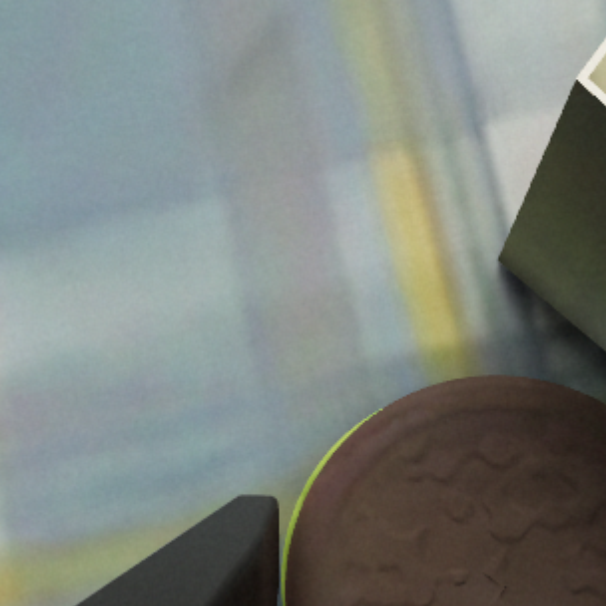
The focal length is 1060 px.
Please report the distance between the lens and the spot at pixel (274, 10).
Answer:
About 14.3 cm
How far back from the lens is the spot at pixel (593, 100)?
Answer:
About 8.0 cm
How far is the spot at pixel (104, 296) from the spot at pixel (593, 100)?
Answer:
About 7.5 cm
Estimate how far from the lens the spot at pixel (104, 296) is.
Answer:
About 13.7 cm
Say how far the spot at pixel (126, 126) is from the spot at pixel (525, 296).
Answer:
About 5.6 cm
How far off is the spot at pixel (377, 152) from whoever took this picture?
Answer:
About 13.8 cm
